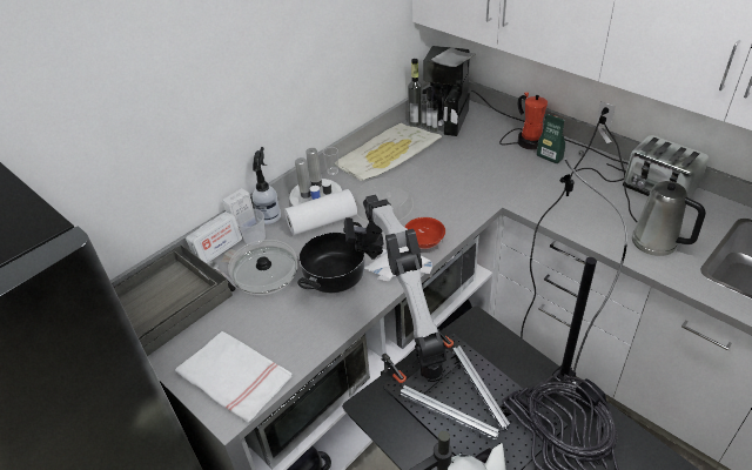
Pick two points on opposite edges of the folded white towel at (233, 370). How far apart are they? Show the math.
Real span ~ 22.1 cm
Edge pixels: (214, 400), (249, 347)
Span in pixels = sqrt((249 - 214)**2 + (400 - 347)**2) = 64 px
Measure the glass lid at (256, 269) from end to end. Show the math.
Real span ~ 24.7 cm
Edge pixels: (231, 269), (297, 269)
Span in pixels = 297 - 231 = 66 px
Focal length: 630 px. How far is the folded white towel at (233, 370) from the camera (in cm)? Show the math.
Depth = focal length * real span / span in pixels = 630 * 22.1 / 64 = 217.5 cm
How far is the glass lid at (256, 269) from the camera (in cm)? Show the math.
Depth = focal length * real span / span in pixels = 630 * 24.7 / 66 = 235.8 cm
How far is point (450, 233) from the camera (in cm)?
254.9
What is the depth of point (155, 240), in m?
2.388
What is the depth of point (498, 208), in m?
2.647
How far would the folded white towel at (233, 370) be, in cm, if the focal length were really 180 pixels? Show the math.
Depth = focal length * real span / span in pixels = 180 * 22.1 / 64 = 62.2 cm
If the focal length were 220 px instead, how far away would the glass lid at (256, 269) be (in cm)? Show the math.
Depth = focal length * real span / span in pixels = 220 * 24.7 / 66 = 82.3 cm
